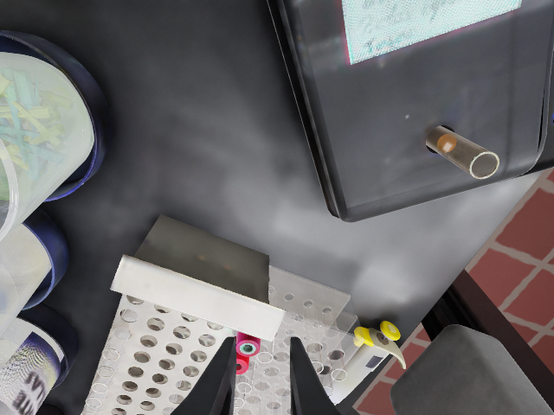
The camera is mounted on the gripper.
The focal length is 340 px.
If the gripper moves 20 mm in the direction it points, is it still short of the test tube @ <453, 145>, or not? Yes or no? Yes.
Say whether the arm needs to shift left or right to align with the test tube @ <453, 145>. Right.
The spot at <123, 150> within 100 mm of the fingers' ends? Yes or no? No.
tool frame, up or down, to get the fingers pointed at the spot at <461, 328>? Down.
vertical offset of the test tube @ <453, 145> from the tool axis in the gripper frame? 61 mm up.
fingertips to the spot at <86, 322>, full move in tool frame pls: 176 mm to the left, then 139 mm down, then 149 mm forward.
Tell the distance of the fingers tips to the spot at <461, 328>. ~421 mm.
